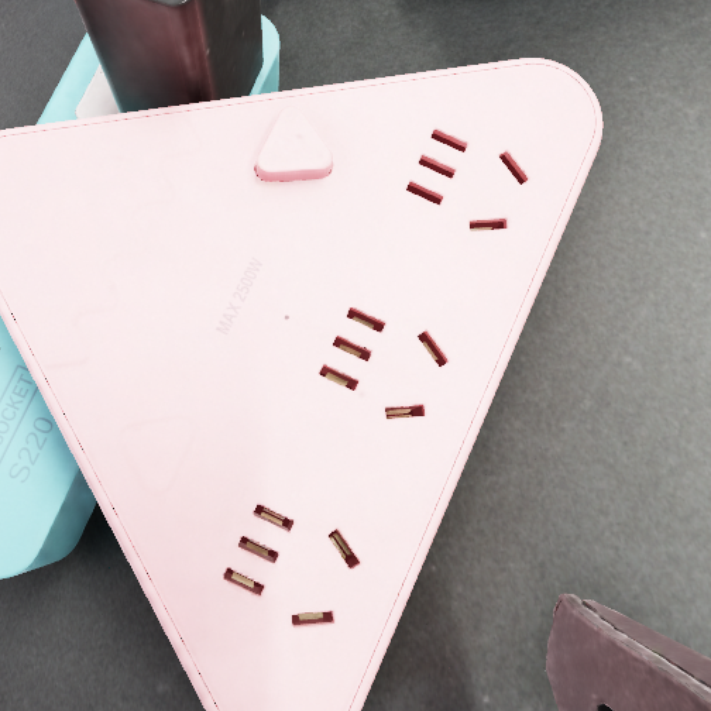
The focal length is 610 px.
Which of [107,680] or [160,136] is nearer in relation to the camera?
[160,136]

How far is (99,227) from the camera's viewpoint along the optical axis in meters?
0.114

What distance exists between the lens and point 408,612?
13.6 cm

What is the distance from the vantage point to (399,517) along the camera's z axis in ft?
0.373

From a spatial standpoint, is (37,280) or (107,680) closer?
(37,280)

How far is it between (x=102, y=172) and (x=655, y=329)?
0.125m

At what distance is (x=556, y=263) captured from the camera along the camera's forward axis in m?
0.158

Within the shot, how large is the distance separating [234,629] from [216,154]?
92 mm

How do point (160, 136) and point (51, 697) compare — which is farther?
point (51, 697)

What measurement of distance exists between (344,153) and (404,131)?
13 mm

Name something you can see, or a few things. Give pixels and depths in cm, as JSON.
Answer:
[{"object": "pink triangular socket", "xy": [295, 412], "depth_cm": 11.4}]

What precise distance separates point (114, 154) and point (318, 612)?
0.323ft

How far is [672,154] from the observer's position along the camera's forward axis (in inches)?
6.39

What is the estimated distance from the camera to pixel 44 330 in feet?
0.357

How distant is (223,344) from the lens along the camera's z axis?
0.114 metres

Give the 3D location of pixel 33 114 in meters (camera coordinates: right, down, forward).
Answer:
(-0.126, -0.092, 0.222)

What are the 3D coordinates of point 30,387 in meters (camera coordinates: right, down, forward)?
(-0.079, 0.008, 0.135)

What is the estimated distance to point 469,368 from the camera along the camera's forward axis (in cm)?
12.1
